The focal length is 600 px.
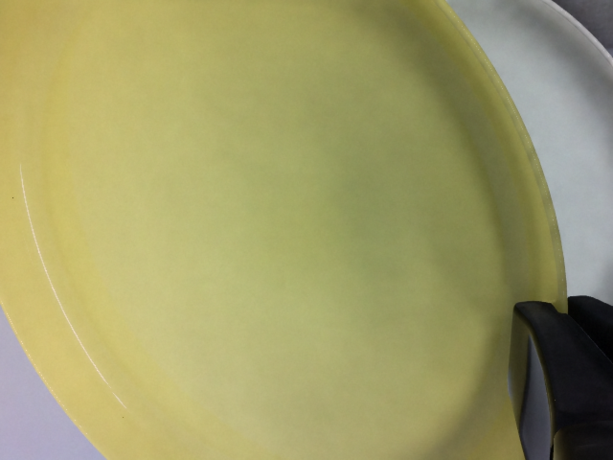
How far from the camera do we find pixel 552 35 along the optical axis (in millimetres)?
195

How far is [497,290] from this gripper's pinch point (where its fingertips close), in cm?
1.7

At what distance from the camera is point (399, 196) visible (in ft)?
0.454

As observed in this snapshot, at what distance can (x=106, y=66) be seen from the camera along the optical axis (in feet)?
0.563

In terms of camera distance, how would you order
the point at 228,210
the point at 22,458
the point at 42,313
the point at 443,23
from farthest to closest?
1. the point at 22,458
2. the point at 42,313
3. the point at 228,210
4. the point at 443,23

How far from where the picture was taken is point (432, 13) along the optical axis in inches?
4.49

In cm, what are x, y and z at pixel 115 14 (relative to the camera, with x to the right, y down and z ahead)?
(-5.2, -5.8, 16.4)

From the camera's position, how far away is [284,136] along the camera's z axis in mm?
149

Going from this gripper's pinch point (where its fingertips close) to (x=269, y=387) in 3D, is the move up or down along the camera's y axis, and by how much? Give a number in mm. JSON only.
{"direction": "down", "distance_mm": 24}

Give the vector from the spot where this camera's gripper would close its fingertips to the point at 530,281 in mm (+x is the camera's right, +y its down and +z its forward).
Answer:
(0, -12, 7)

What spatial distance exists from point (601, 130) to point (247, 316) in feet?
0.425

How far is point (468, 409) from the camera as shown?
5.83 inches

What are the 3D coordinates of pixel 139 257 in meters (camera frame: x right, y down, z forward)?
(-0.053, 0.009, 0.192)

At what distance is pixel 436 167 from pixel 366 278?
1.36 inches

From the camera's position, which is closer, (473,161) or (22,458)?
(473,161)

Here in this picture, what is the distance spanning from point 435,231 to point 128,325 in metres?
0.118

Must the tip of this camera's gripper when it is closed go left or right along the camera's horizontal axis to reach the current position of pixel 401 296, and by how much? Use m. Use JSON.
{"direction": "left", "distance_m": 0.024}

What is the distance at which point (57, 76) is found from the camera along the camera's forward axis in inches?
7.20

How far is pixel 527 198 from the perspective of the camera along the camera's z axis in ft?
0.394

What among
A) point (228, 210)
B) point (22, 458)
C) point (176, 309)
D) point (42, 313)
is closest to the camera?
point (228, 210)

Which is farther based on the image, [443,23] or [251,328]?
[251,328]

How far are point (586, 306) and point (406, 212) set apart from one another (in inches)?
1.74

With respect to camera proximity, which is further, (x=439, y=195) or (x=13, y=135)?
(x=13, y=135)

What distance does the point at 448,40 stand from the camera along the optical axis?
0.118 meters

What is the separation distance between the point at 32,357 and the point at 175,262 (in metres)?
0.071

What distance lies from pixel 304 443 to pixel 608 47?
156 millimetres

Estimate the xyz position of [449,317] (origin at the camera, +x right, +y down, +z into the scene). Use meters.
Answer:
(0.034, 0.021, 0.142)
